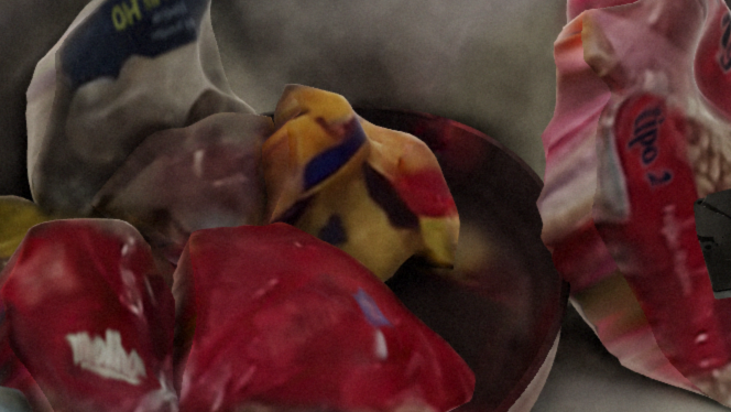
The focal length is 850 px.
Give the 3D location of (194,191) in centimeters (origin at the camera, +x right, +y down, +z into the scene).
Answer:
(-9.7, -0.8, 47.9)

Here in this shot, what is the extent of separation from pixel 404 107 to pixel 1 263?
0.259 metres

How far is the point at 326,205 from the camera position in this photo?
18.20 inches

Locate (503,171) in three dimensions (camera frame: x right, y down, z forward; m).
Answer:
(0.083, -0.021, 0.510)

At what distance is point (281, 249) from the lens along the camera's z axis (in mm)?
406

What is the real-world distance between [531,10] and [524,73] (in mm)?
40

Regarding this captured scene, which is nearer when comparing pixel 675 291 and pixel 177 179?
pixel 675 291

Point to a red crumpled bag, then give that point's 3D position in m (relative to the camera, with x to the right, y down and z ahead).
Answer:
[251,349], at (-0.049, 0.061, 0.363)

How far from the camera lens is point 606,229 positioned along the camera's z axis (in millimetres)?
376

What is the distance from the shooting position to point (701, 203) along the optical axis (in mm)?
278

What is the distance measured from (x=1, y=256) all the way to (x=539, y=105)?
0.317 meters

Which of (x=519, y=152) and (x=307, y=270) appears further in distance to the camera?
(x=519, y=152)

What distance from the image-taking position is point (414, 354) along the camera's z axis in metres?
0.380

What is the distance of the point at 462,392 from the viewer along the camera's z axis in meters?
0.380

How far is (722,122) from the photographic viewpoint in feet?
1.274

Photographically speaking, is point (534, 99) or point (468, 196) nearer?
point (534, 99)

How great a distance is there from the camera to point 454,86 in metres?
0.519

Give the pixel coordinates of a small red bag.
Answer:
(106, 321)

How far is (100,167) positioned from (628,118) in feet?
0.989
